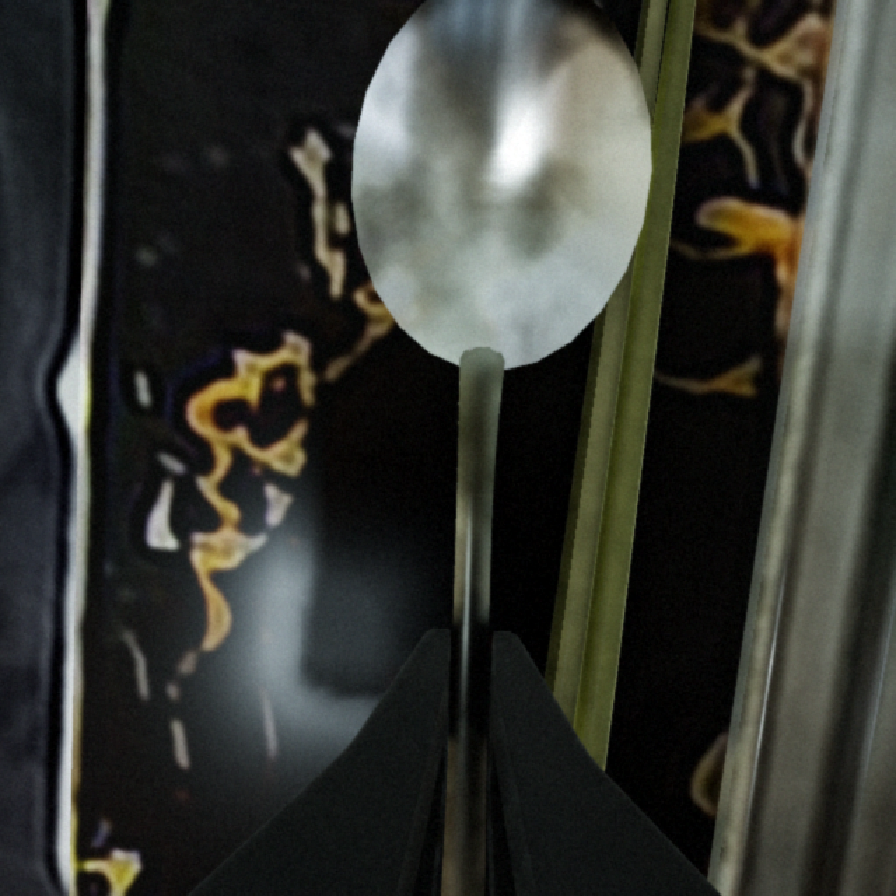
Question: Please say distance from gripper finger tip until the green chopstick at <595, 681>. Use mm. Digits only.
Answer: 43

